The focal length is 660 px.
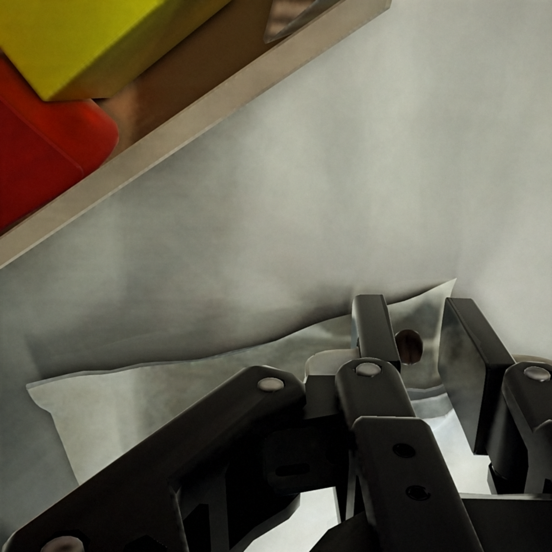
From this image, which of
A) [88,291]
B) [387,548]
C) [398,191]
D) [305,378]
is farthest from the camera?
[88,291]

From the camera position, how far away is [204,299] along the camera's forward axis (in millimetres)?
186

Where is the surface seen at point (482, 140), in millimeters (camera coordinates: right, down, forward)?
(49, -32, 157)

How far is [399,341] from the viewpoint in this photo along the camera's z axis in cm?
17.0

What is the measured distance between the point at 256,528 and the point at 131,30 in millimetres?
96

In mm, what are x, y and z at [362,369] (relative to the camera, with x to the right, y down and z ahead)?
(16, 17, 122)

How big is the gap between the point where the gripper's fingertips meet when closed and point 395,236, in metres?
0.024

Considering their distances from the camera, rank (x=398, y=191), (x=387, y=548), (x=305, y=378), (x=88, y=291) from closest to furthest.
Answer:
(x=387, y=548)
(x=305, y=378)
(x=398, y=191)
(x=88, y=291)

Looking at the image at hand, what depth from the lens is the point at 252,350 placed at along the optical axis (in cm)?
17.7

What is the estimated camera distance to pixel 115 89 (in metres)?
0.156

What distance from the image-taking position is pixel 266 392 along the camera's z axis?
0.115 metres

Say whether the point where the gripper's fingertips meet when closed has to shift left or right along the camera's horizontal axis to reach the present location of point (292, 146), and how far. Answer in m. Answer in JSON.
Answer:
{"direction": "left", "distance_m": 0.030}

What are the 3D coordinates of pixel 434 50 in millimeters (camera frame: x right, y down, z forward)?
(36, -52, 150)

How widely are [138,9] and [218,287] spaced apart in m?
0.081

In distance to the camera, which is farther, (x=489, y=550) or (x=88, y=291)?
(x=88, y=291)

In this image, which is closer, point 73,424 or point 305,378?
point 305,378

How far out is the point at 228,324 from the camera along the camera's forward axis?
0.188 metres

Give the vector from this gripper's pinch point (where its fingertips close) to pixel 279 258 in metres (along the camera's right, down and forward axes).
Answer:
(-0.033, -0.019, 0.009)

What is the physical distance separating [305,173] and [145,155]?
0.223 ft

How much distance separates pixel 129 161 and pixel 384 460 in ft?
0.199

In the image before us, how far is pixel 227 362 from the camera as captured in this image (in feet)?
0.586

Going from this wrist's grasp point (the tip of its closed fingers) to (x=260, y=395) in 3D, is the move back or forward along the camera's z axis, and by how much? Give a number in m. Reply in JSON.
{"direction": "back", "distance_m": 0.054}

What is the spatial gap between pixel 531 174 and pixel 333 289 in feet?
0.189

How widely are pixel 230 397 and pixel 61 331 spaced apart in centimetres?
10.2

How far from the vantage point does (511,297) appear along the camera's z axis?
0.171m

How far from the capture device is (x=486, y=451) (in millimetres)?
136
